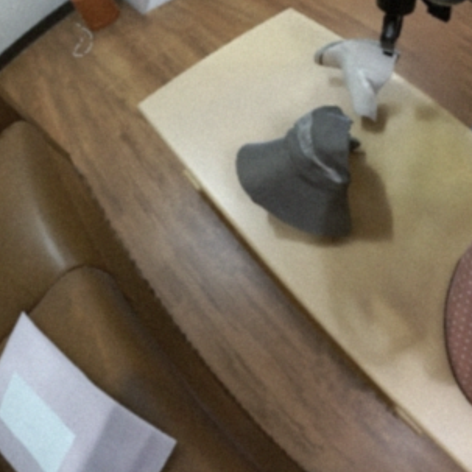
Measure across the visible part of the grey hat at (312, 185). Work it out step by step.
Physical span: about 19.1 cm
Edges: (286, 133), (339, 236)
Span in pixels = sqrt((339 - 286)^2 + (236 - 133)^2) = 116 px
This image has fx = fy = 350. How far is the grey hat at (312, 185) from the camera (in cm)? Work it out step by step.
Depth = focal length * physical span / span in pixels = 350 * 19.1 / 116 = 57.6 cm
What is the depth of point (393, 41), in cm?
55.5
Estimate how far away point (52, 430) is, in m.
0.451
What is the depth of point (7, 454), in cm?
44.1
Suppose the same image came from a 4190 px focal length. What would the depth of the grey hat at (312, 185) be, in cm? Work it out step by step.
Depth = focal length * physical span / span in pixels = 4190 * 19.1 / 116 = 689.9 cm
